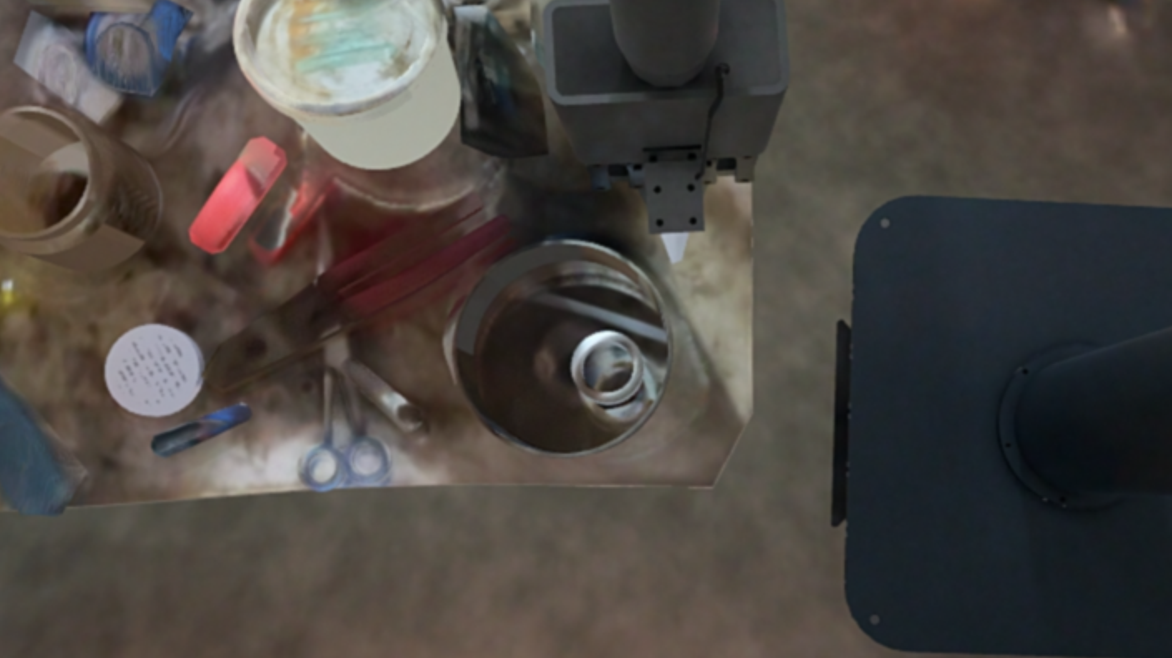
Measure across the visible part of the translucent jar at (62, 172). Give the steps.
Real span ≈ 8.7 cm
Edge pixels: (32, 257), (83, 116)
Span in pixels = √((83 − 32)² + (257 − 116)²) = 150 px
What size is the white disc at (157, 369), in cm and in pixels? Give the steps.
Real span ≈ 5.9 cm
Edge pixels: (104, 363), (200, 375)
Span in pixels = √((200 − 104)² + (375 − 363)²) = 97 px
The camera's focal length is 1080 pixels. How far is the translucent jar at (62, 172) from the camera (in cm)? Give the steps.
Depth = focal length × real span / span in pixels = 1080 × 8.7 / 150 = 62.6 cm
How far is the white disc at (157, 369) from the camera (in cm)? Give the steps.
Depth = focal length × real span / span in pixels = 1080 × 5.9 / 97 = 65.7 cm
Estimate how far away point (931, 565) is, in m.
1.23
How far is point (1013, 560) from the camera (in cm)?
123.7
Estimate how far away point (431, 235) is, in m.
0.68
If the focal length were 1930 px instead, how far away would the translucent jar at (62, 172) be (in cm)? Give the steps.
Depth = focal length × real span / span in pixels = 1930 × 8.7 / 150 = 111.9 cm
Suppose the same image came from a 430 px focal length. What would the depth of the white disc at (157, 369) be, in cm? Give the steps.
Depth = focal length × real span / span in pixels = 430 × 5.9 / 97 = 26.2 cm
